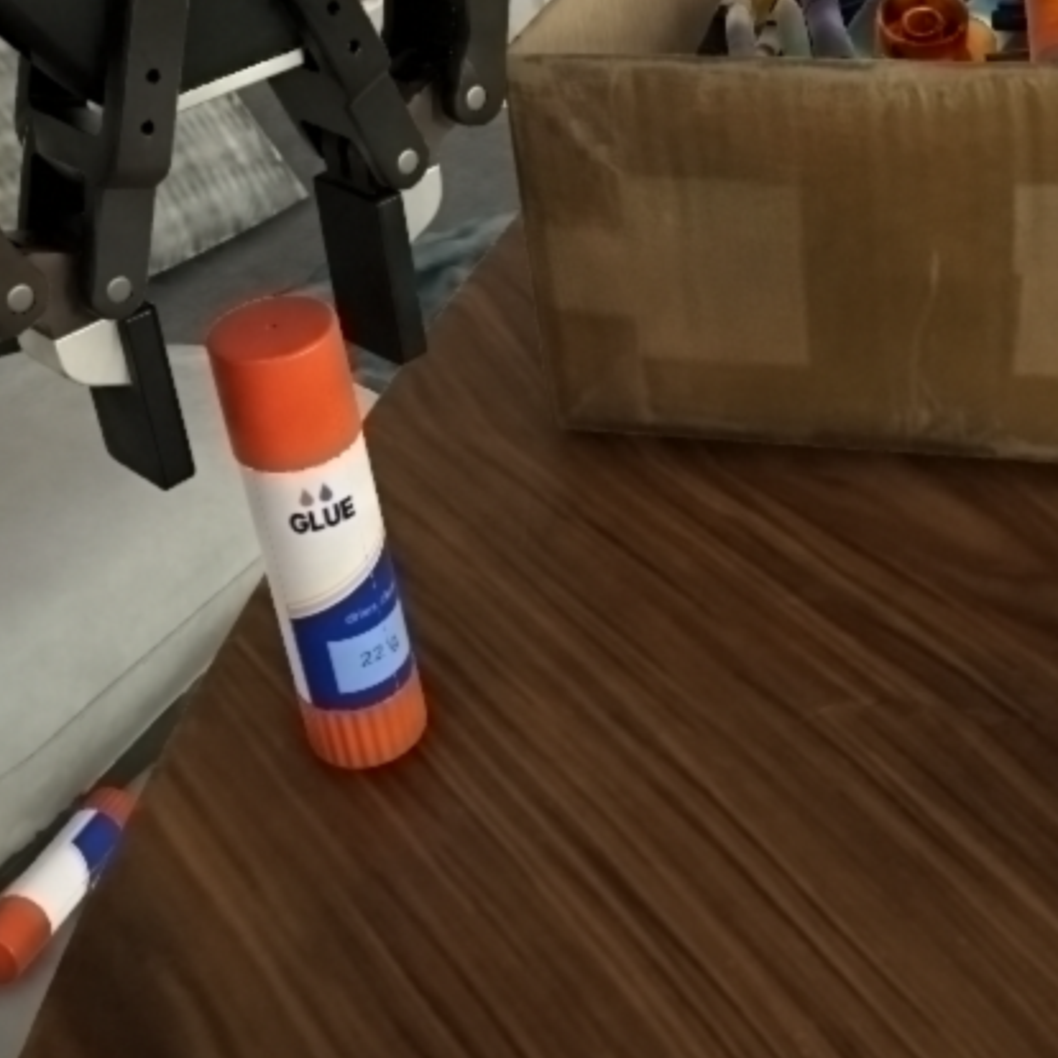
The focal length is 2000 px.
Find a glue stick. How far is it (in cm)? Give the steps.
Location: (366, 642)
Endpoints: (278, 620), (398, 590)
Apparent span = √((398 - 278)² + (620 - 590)²) = 124 px
True span ≈ 2.6 cm
Depth = focal length · true span / apparent span = 2000 · 2.6 / 124 = 41.9 cm
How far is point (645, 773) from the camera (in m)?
0.425
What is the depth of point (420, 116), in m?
0.394
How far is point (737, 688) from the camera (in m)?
0.444
